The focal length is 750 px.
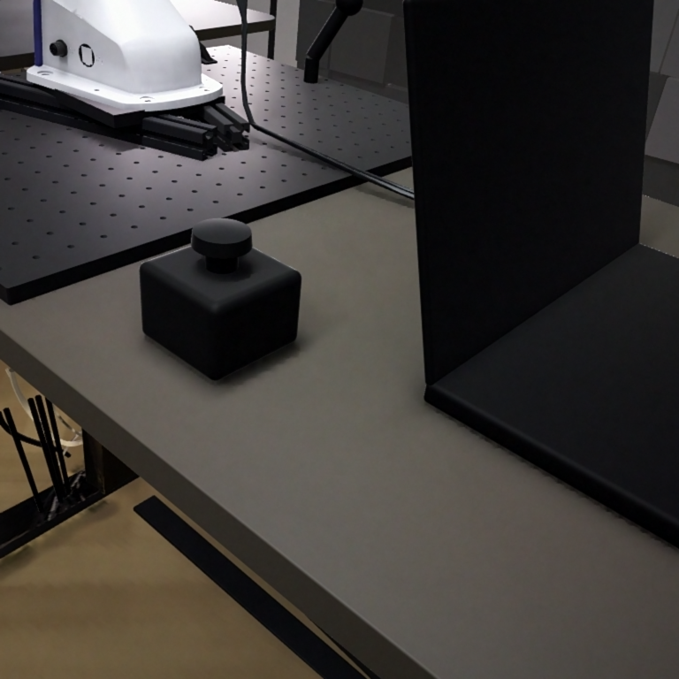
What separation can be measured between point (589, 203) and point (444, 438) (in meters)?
0.26

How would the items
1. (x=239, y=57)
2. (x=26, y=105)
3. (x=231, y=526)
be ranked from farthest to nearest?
(x=239, y=57) > (x=26, y=105) > (x=231, y=526)

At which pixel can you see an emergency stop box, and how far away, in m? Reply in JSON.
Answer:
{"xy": [208, 297], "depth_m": 0.465}

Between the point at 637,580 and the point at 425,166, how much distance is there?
250 mm

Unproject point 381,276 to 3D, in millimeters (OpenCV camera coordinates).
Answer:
(36, -54, 636)

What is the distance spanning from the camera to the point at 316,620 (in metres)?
0.38

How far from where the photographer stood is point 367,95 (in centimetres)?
104.8

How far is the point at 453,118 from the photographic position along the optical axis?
1.449 feet

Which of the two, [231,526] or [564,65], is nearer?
[231,526]

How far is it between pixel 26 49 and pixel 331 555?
0.97 meters

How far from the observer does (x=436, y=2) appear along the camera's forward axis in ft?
1.34

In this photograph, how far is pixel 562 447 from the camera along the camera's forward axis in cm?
44.2

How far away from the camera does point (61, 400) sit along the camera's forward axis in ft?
1.61

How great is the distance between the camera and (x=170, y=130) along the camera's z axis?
30.42 inches

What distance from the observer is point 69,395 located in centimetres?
47.9

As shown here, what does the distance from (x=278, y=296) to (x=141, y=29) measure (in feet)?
1.43

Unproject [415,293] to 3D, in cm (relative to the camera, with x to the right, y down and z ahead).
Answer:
(6.3, -3.8, 61.7)
